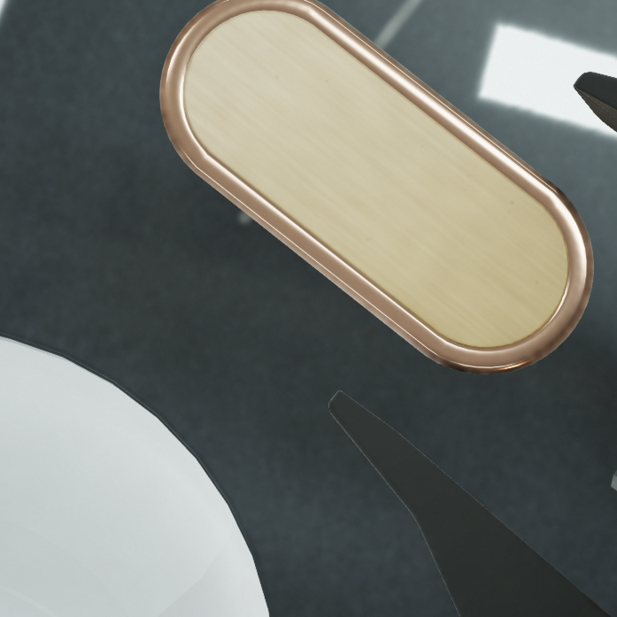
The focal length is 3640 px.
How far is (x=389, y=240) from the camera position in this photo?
0.58m

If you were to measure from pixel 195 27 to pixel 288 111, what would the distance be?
20 millimetres

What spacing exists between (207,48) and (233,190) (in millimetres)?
23

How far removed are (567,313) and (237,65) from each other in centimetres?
6.6

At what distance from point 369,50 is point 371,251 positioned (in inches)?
1.27

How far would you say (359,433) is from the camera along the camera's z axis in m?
0.56

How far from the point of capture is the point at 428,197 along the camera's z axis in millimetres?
576

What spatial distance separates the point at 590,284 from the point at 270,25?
65 mm

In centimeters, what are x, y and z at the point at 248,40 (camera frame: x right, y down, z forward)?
(-1.0, -4.3, 58.0)

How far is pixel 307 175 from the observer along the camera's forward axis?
57.7cm

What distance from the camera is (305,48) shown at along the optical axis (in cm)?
57.9

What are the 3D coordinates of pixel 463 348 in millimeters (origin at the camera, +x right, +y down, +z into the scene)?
(24, 6, 573)

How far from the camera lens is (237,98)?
579 mm

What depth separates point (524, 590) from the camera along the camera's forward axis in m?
0.52

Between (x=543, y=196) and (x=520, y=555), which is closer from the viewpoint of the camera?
(x=520, y=555)

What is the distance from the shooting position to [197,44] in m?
0.58

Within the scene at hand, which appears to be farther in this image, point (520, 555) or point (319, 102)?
point (319, 102)

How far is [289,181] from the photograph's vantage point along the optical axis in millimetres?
577

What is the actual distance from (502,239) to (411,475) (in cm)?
4.8

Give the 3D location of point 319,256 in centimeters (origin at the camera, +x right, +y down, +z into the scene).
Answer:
(0.2, -0.8, 57.6)
